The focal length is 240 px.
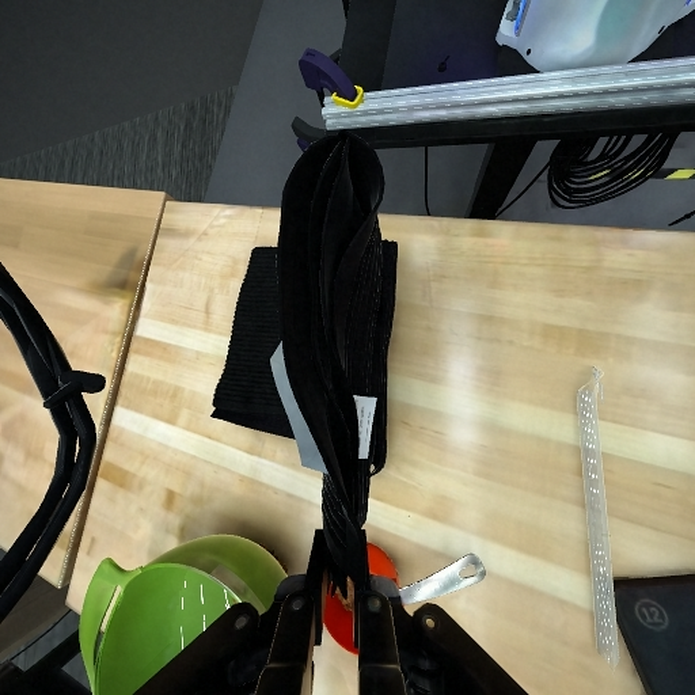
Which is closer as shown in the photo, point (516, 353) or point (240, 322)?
point (516, 353)

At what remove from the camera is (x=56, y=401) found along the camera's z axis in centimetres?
7.7

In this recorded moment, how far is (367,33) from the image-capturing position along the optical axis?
0.38 m

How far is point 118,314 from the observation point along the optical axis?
363 mm

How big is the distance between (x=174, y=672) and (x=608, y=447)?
1.029 feet

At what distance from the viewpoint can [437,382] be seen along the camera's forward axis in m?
0.25

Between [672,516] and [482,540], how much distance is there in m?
0.15

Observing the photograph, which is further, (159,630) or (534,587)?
(159,630)

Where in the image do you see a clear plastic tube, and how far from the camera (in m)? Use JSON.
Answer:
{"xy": [591, 481], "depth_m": 0.203}

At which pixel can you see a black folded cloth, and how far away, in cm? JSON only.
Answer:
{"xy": [289, 321], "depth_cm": 10.0}

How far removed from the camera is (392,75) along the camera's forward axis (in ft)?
1.11

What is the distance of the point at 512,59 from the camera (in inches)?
11.21

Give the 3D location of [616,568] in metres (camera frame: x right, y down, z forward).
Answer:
(0.228, 0.186, 0.203)

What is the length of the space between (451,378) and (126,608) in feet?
1.27

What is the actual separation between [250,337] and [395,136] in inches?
13.78

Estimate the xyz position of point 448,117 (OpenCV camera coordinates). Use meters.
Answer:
(0.129, -0.293, 0.306)

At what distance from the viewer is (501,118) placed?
0.980 ft

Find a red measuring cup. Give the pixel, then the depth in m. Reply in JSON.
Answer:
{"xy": [380, 564], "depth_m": 0.227}

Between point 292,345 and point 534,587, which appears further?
point 534,587

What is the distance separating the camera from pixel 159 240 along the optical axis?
359 mm
